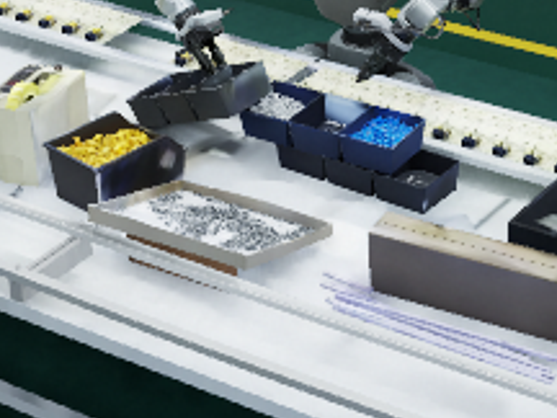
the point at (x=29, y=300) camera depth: 11 feet.
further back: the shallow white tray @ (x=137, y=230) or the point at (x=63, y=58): The point at (x=63, y=58).
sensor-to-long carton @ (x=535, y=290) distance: 11 feet.
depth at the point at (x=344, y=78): 13 feet.
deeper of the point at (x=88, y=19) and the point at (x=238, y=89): The point at (x=88, y=19).
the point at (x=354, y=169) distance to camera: 12 feet.
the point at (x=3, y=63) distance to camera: 14 feet.
